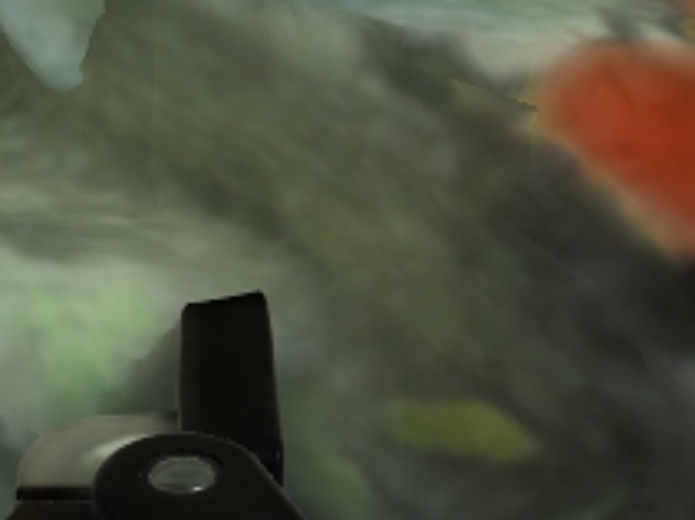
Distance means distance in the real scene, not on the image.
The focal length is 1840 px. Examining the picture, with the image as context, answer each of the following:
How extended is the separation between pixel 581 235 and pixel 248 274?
0.030 m

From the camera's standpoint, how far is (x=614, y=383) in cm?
13.7

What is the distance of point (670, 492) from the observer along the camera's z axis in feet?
0.444

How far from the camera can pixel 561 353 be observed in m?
0.140

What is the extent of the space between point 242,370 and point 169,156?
0.094 feet

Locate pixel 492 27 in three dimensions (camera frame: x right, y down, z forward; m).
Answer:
(0.011, -0.018, 0.146)

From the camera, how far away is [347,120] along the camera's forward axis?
15.0 cm

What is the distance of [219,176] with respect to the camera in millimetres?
161

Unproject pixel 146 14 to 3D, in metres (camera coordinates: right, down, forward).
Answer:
(-0.017, -0.021, 0.157)

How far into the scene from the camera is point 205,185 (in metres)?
0.161

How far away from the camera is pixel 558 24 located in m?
0.147

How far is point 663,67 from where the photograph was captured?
0.144 metres

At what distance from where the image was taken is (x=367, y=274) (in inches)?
6.00

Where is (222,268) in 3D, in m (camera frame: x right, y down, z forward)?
(-0.011, 0.001, 0.155)
